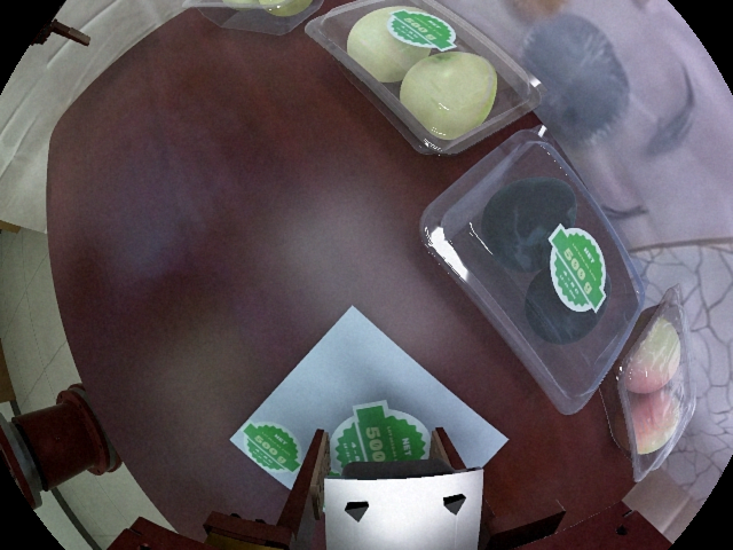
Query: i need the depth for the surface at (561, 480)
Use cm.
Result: Its depth is about 19.0 cm.
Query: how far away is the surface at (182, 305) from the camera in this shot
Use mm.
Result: 202 mm.
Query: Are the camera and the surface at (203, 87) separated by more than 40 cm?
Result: No.
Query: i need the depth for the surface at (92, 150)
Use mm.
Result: I'd estimate 217 mm.
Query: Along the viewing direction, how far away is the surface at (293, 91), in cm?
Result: Around 22.3 cm.
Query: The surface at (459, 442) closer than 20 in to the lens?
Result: Yes.
